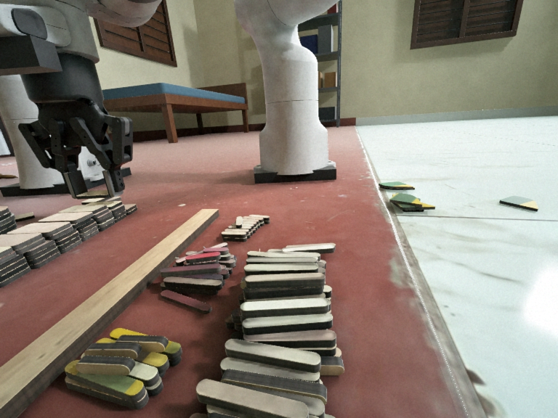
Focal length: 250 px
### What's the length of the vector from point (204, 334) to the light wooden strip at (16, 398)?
about 0.085 metres

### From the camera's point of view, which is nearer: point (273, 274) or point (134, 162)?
point (273, 274)

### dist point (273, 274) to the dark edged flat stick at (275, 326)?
about 0.032 metres

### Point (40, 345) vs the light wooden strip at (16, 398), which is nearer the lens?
the light wooden strip at (16, 398)

